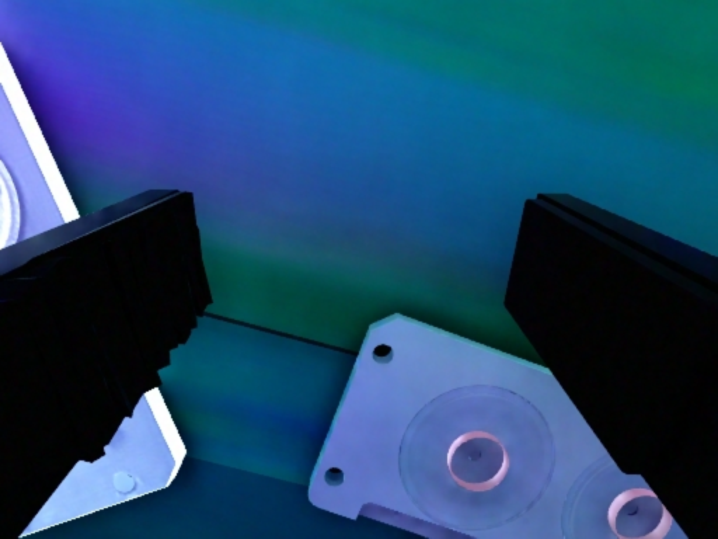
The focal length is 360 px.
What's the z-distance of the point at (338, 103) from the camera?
11.7 centimetres
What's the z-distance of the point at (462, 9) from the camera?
11.4 centimetres
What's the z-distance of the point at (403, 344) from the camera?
11.9 centimetres
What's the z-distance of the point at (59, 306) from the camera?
4.3 centimetres
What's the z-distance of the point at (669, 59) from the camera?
11.6 centimetres
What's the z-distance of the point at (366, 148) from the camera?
11.9 centimetres
